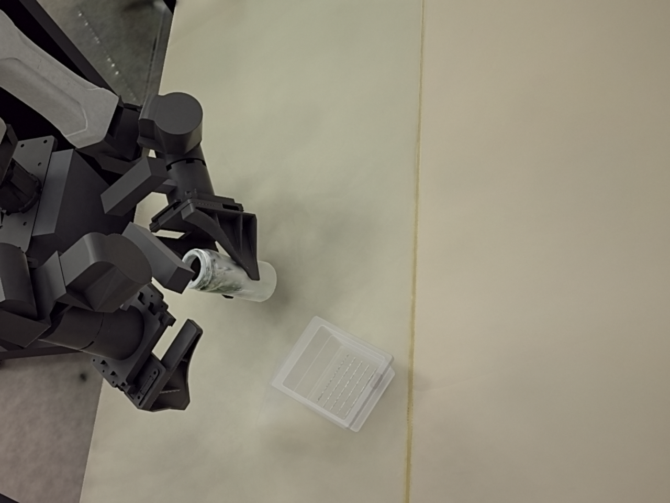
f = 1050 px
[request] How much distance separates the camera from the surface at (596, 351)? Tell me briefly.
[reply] It's 4 feet away.
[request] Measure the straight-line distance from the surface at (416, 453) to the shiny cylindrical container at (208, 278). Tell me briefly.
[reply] That's roughly 1 foot.
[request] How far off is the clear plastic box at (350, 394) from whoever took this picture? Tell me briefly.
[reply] 4 feet from the camera.
